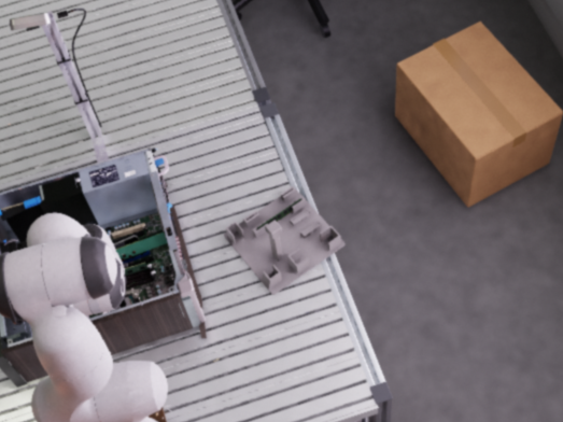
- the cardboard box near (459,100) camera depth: 10 feet
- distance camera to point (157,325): 7 feet
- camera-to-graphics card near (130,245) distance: 8 feet
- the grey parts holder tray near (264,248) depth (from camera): 8 feet
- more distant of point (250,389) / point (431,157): Point (431,157)
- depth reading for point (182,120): 9 feet
